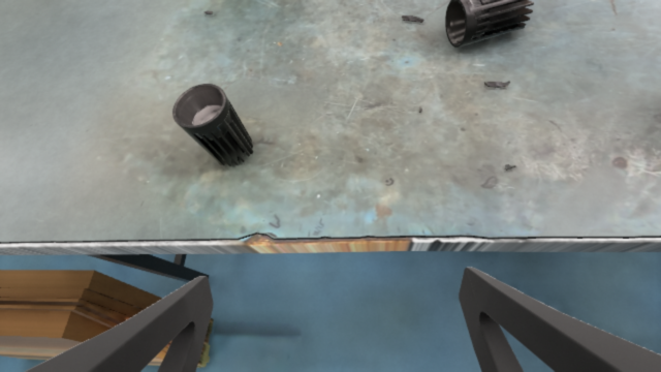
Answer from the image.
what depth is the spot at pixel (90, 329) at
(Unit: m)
about 0.641 meters
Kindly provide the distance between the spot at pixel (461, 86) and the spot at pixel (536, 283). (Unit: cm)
about 94.7 centimeters
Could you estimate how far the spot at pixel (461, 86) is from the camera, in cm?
about 33.2 centimeters
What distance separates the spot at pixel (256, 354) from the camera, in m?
about 1.025 meters
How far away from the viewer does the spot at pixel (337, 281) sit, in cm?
about 109.0 centimeters
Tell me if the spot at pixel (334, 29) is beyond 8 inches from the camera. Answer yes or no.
yes
